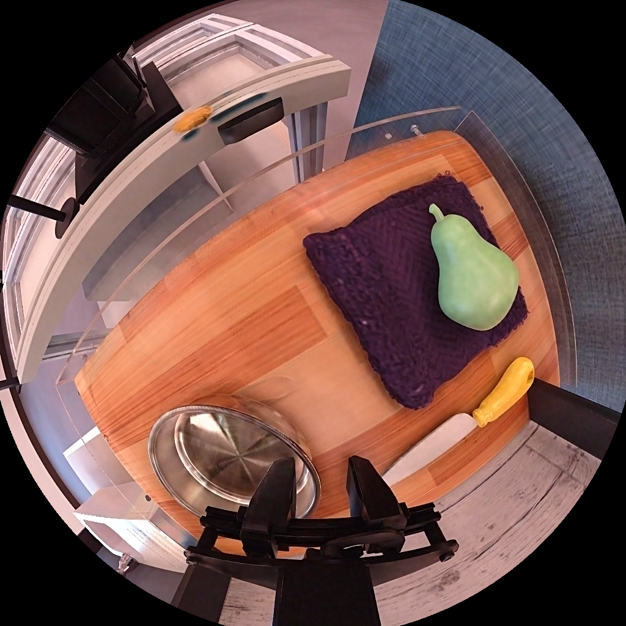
Query: Q: lateral offset of point [253, 401] from the end effector's fingertips. Report lengths in inches.
Result: left: 1.4 inches
Query: What's the camera depth reading for point [253, 401]? Report lengths in inches.
Result: 4.2 inches
Query: Shift needed to aim at point [495, 459], excluding any forward motion? Report lengths in inches.
Result: right: 5.8 inches and down: 1.4 inches
Query: sideways offset point [298, 472] vs gripper
Report lengths in inches.
Result: left: 0.5 inches
Query: Which direction, up or down in its own view, must the hand go to point right at point [253, 401]?
Result: up
Query: Give the depth of point [495, 459] relative to the camera. Report lengths in inches.
Result: 4.4 inches
